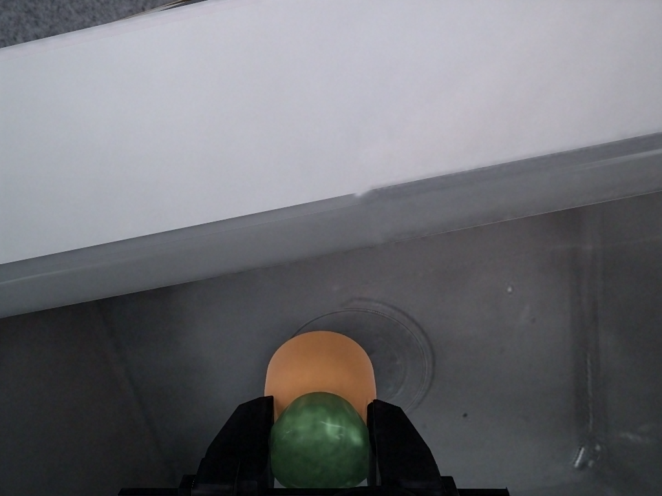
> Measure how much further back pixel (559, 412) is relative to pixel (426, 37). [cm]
roughly 12.3 cm
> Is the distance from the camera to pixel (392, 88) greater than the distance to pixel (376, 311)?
no
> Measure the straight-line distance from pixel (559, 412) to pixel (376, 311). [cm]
roughly 9.0 cm
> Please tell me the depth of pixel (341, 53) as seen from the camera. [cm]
roughly 13.4 cm
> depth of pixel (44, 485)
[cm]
roughly 20.4 cm
